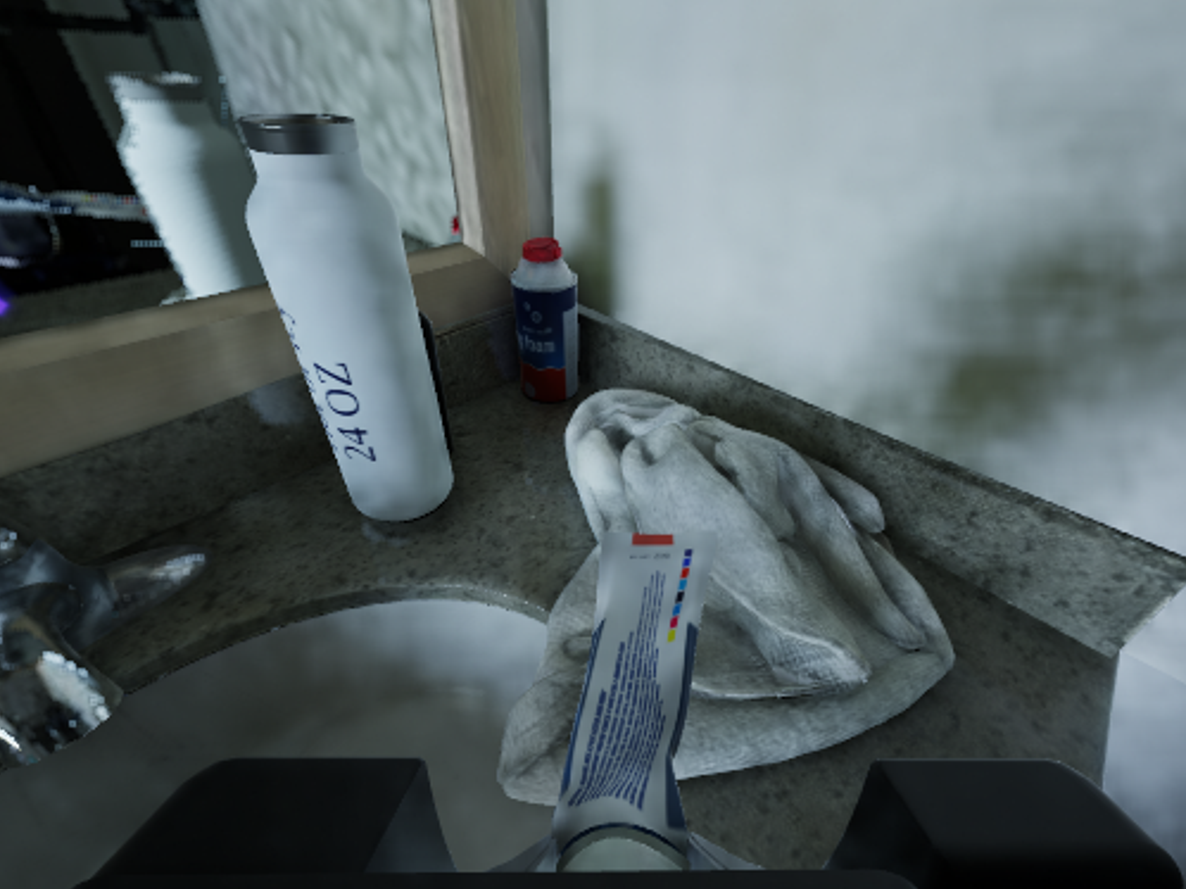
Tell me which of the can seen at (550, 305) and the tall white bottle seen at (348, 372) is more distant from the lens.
The can

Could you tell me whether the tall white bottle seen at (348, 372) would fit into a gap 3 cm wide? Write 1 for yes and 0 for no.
0

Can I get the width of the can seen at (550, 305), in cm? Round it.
Approx. 6 cm

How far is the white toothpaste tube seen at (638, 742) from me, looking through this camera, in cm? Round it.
Approx. 16 cm

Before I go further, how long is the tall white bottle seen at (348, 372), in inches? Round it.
Approx. 10 in

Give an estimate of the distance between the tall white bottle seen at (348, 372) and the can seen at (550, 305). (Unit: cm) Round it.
Approx. 22 cm

